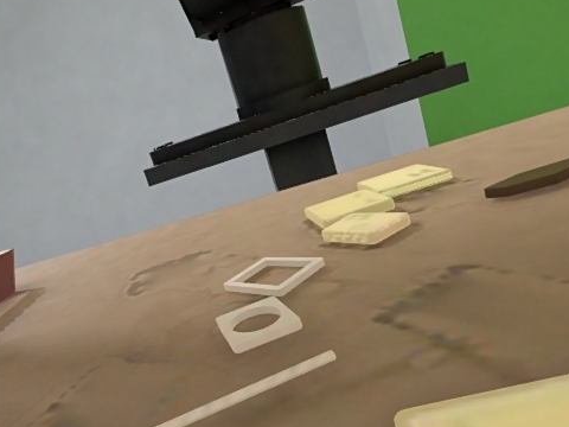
distance camera to pixel (273, 83): 0.309 m.
distance camera to pixel (328, 163): 0.335 m.
nearest pick (pixel (407, 178), pixel (244, 59)): Pixel (407, 178).
